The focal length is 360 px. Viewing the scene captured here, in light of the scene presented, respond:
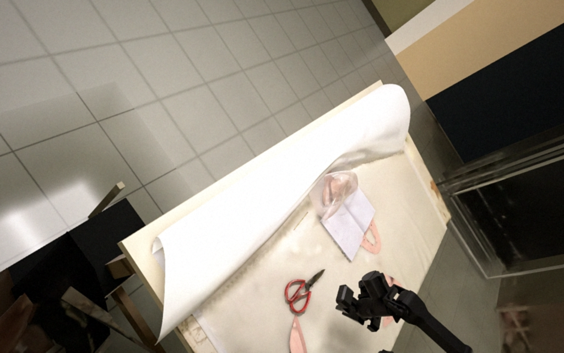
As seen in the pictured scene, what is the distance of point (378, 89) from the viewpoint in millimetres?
1793

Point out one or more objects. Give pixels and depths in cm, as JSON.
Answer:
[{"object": "open notebook", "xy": [351, 226], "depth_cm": 143.3}, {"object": "red handled scissors", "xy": [314, 279], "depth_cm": 121.2}]

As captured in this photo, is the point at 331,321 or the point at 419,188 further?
the point at 419,188

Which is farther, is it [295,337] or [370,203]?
[370,203]

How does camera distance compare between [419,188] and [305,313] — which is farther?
[419,188]

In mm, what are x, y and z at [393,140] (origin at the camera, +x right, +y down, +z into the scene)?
(538, -174, 1744)

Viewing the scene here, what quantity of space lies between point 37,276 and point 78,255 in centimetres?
12.0

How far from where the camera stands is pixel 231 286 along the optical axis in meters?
1.006

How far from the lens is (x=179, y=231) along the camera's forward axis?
88.1 cm

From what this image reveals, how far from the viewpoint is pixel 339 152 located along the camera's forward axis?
129.8 cm

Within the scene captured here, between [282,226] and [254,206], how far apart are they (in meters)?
0.230

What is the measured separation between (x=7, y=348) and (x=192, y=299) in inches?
20.51

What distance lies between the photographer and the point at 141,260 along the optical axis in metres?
0.865

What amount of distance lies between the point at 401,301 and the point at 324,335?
318 millimetres

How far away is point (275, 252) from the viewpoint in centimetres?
114.7

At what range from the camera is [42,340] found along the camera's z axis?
1007 millimetres

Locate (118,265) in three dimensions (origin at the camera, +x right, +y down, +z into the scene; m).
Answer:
(-0.531, 0.287, 1.175)

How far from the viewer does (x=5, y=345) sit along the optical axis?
36.01 inches
